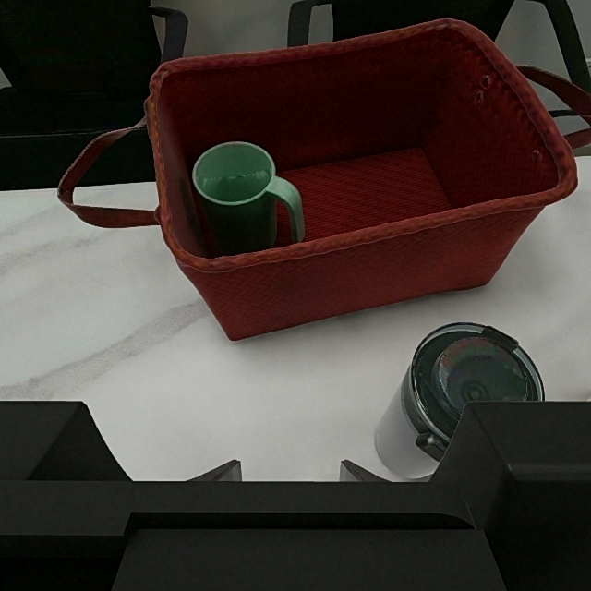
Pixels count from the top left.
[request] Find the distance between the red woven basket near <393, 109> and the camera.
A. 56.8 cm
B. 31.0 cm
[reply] A
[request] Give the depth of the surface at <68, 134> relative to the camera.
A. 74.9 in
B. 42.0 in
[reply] B
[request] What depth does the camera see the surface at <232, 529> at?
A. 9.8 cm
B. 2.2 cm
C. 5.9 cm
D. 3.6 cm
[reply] D
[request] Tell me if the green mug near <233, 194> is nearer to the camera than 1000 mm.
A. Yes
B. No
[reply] A
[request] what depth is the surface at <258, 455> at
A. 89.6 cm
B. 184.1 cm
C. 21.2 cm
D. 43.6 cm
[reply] D
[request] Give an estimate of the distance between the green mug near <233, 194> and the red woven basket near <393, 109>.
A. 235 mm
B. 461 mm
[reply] A
